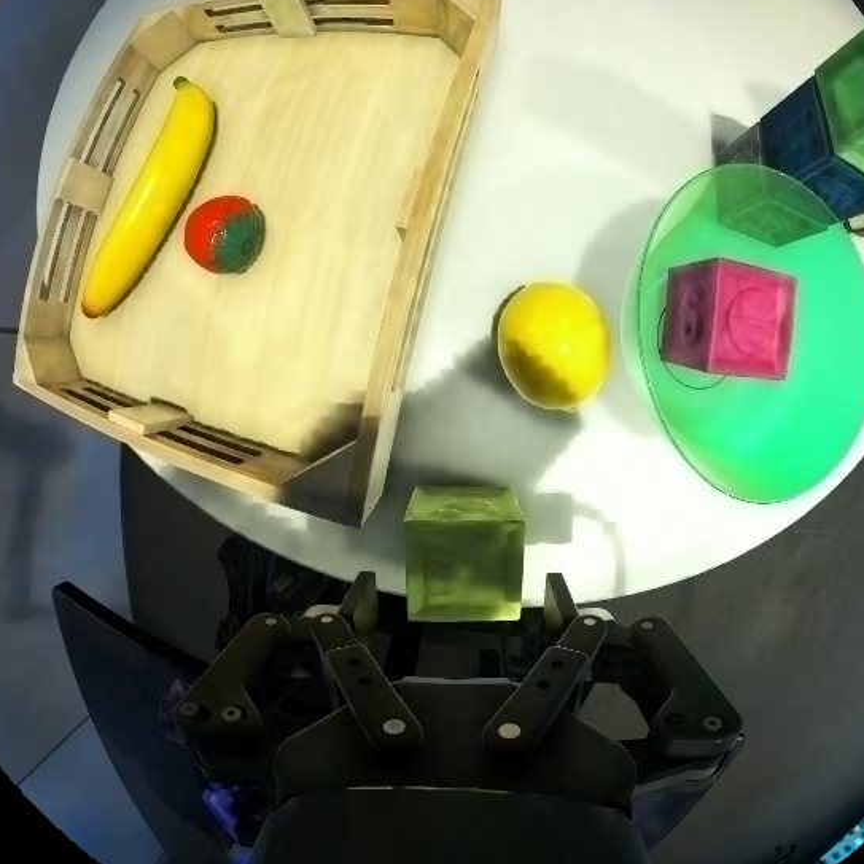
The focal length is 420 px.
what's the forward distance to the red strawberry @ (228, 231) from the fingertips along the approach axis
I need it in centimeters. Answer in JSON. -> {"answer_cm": 1.7}
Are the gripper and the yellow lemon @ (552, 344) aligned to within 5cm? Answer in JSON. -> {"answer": false}
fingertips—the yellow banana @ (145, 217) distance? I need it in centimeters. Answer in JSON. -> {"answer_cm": 27.2}
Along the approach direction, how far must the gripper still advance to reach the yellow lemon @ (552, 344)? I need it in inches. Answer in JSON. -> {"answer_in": 0.2}
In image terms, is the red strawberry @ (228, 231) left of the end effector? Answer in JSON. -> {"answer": true}
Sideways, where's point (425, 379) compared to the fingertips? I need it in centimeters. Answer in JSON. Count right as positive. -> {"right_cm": -2.0}
